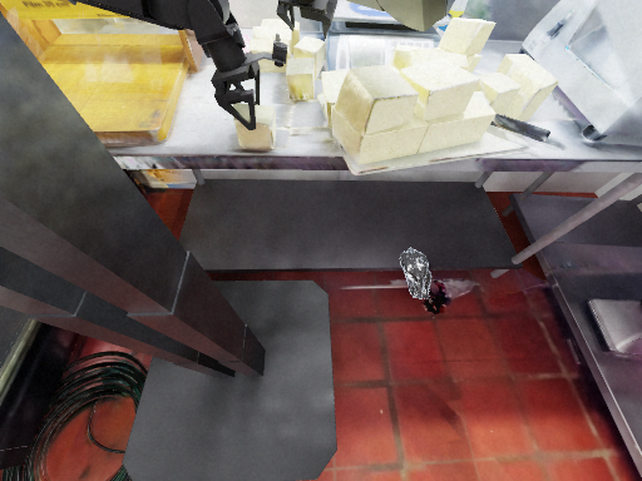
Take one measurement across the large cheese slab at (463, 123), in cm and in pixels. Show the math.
Physical size ≈ 18.4 cm
Endpoints: (417, 150), (491, 107)
Size in pixels = √((491 − 417)² + (150 − 107)²) = 86 px
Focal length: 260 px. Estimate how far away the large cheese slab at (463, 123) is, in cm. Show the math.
Distance from the camera = focal length × physical size ÷ size in pixels = 260 × 18.4 ÷ 86 = 55.6 cm
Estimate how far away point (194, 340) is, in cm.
36.7
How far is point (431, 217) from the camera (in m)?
1.365
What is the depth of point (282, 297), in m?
0.997
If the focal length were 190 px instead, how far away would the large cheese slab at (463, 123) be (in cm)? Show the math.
Distance from the camera = focal length × physical size ÷ size in pixels = 190 × 18.4 ÷ 86 = 40.7 cm
